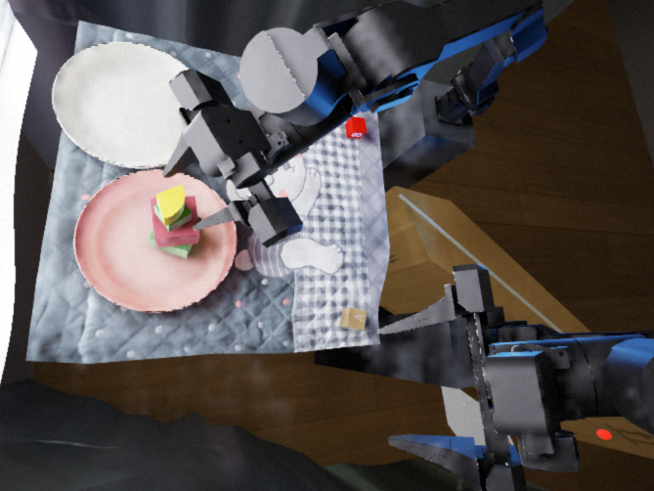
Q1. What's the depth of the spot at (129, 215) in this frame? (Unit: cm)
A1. 52.9 cm

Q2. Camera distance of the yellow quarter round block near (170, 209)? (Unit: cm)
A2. 39.9 cm

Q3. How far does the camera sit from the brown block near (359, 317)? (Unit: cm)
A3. 59.5 cm

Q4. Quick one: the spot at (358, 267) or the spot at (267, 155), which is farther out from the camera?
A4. the spot at (358, 267)

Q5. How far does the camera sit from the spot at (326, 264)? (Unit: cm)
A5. 62.7 cm

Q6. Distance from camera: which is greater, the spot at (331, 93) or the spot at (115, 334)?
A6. the spot at (115, 334)

